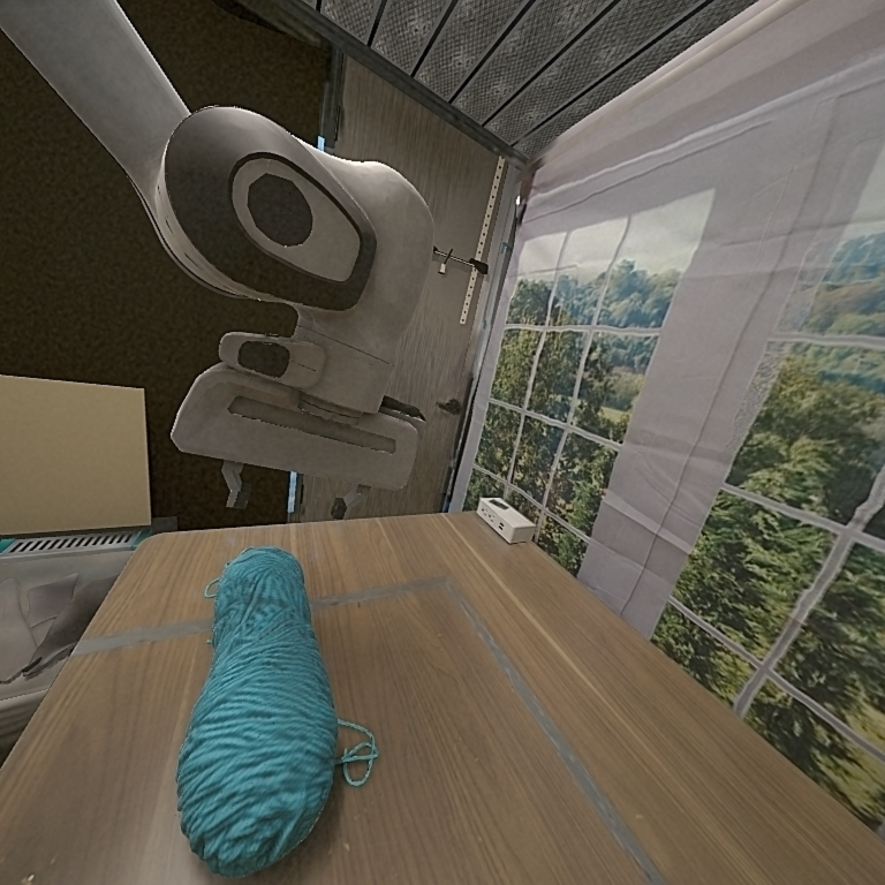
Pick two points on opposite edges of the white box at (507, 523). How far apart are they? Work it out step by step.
Actual size ~ 15.4 cm
Edge pixels: (479, 500), (529, 540)
Apparent size = sqrt((529 - 479)**2 + (540 - 500)**2) = 64 px
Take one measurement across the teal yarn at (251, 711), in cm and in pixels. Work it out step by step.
Actual size ~ 11.1 cm
Edge pixels: (195, 702), (337, 725)
Apparent size = sqrt((337 - 195)**2 + (725 - 702)**2) = 144 px
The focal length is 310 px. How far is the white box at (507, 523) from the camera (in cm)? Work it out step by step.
Depth = focal length * actual size / apparent size = 310 * 15.4 / 64 = 74.6 cm
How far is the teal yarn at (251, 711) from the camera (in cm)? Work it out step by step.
Depth = focal length * actual size / apparent size = 310 * 11.1 / 144 = 23.9 cm
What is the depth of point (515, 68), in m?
1.251
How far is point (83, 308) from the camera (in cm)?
118.2
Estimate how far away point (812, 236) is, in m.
0.365
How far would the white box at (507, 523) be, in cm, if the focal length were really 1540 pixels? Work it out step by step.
Depth = focal length * actual size / apparent size = 1540 * 15.4 / 64 = 370.6 cm
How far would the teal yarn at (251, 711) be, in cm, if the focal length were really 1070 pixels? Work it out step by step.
Depth = focal length * actual size / apparent size = 1070 * 11.1 / 144 = 82.5 cm
